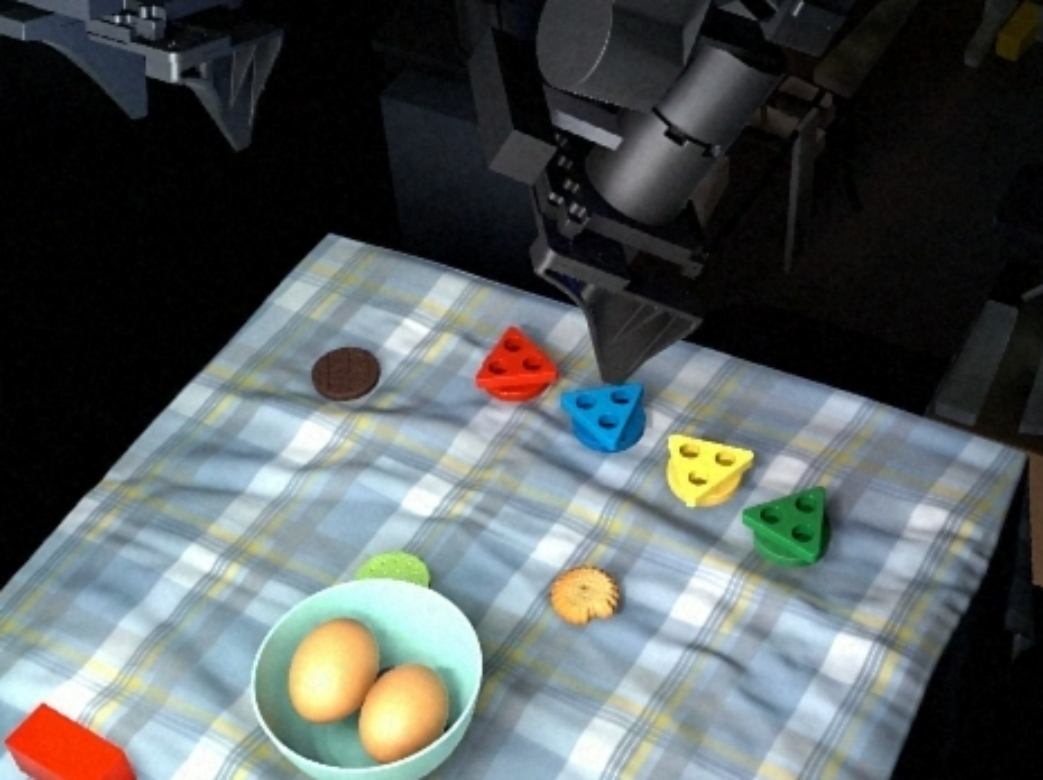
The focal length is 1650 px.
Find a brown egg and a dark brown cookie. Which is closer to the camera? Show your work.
Brown egg: at (337, 678), depth ≈ 84.4 cm
Dark brown cookie: at (357, 373), depth ≈ 105.5 cm
Depths: 84.4 < 105.5
Closer to the camera: brown egg
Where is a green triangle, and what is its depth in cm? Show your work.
Pixel: (781, 530)
Endpoints: (742, 518), (822, 526)
Span in pixels = √((822 - 742)² + (526 - 518)²) = 80 px
Physical span ≈ 4.6 cm
Depth = focal length × physical span / span in pixels = 1650 × 4.6 / 80 = 94.9 cm
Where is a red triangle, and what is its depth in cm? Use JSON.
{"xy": [528, 359], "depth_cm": 104.4}
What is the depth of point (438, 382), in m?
1.057
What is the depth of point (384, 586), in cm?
88.0
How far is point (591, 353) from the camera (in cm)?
106.8
